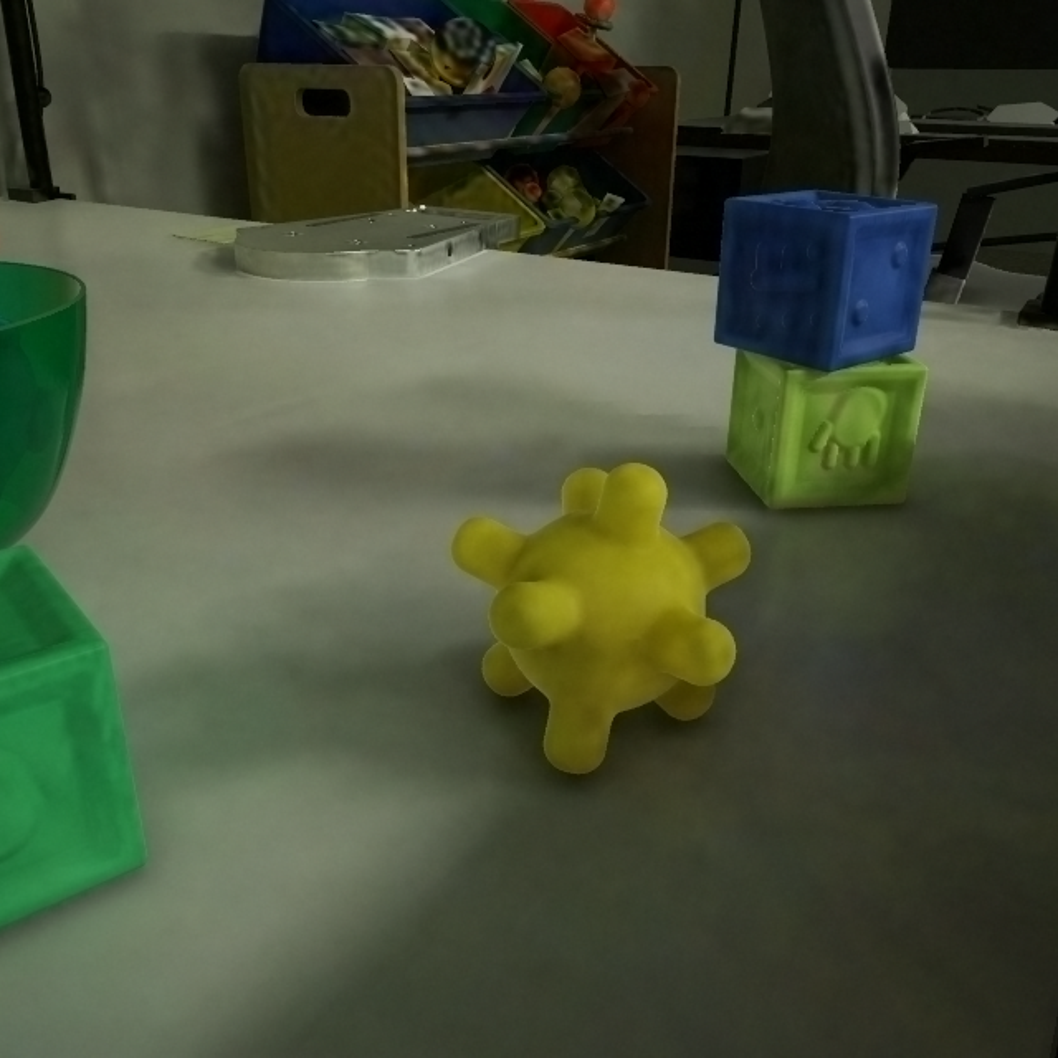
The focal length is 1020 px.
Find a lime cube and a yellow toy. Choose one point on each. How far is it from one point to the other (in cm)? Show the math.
Lime cube: pixel (872, 424), depth: about 37.3 cm
Yellow toy: pixel (584, 589), depth: about 22.6 cm
Difference across the image: about 12.5 cm
Depth difference = 37.3 - 22.6 = 14.7 cm
Straight-line distance = sqrt(difference across the image^2 + depth difference^2) = sqrt(12.5^2 + 14.7^2) = 19.3 cm
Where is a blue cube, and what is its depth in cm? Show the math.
Location: (787, 285)
Edges: (719, 269), (923, 292)
Size in pixels = sqrt((923 - 719)^2 + (292 - 269)^2) = 205 px
True size: about 7.4 cm
Depth = focal length * true size / size in pixels = 1020 * 7.4 / 205 = 36.8 cm
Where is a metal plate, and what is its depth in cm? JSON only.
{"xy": [447, 233], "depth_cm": 85.0}
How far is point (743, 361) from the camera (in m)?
0.406
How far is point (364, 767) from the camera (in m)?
0.241
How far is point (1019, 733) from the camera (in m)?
0.256
